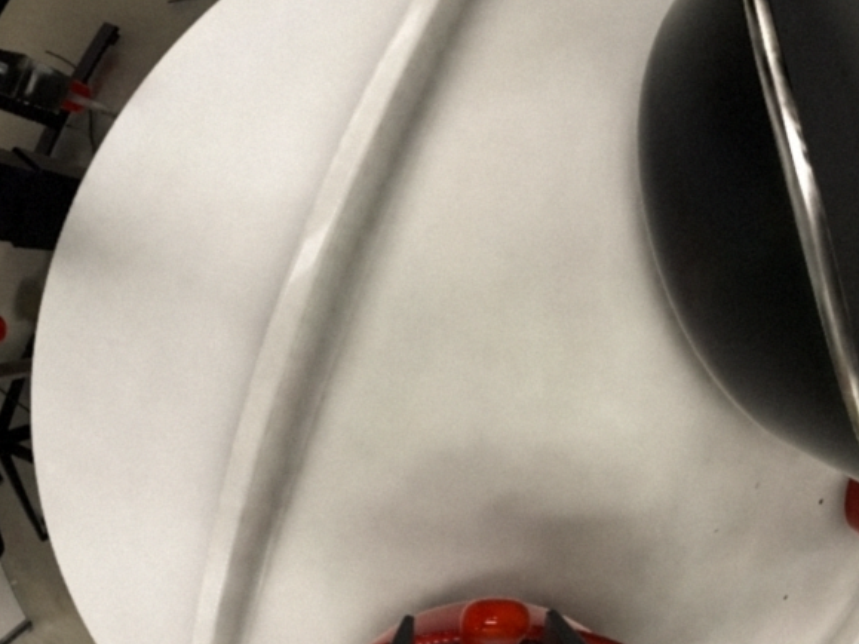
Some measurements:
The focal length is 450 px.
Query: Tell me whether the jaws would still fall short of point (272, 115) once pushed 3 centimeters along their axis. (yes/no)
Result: yes
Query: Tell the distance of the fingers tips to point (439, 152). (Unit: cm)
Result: The straight-line distance between the gripper tips and point (439, 152) is 17.3 centimeters.
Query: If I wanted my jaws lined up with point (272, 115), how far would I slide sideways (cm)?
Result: The side offset from the fingertips to point (272, 115) works out to 8.8 centimeters to the left.
